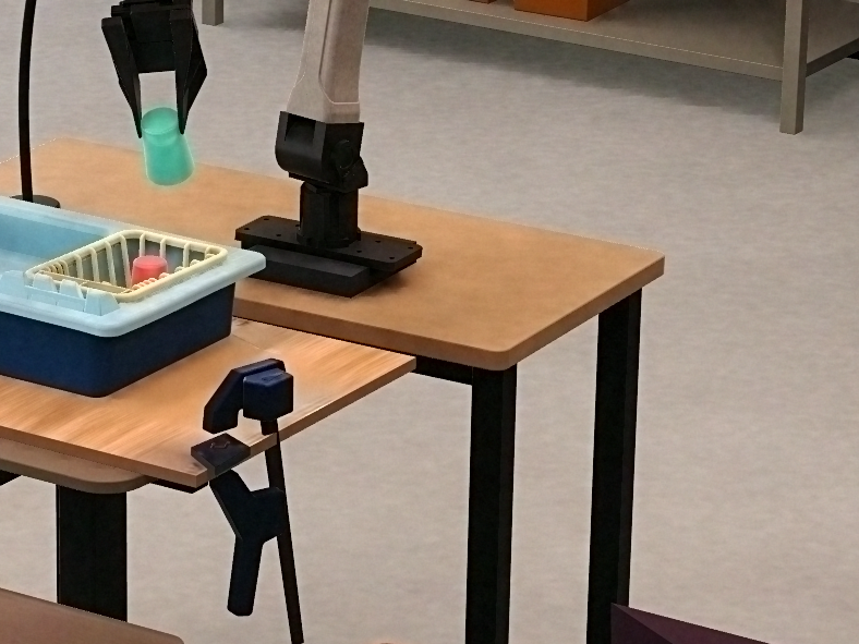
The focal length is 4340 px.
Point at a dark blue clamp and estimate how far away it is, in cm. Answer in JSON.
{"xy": [240, 390], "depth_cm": 407.6}
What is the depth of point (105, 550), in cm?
428.9
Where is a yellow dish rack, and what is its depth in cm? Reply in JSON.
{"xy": [168, 279], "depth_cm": 426.9}
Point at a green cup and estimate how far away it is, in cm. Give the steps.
Pixel: (165, 160)
Edge pixels: (162, 106), (172, 184)
Size in the image = sqrt((172 - 162)^2 + (184 - 106)^2) = 79 px
True size: about 7.9 cm
Depth = focal length * true size / size in the image = 4340 * 7.9 / 79 = 434.0 cm
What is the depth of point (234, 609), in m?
4.156
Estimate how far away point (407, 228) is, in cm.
480.3
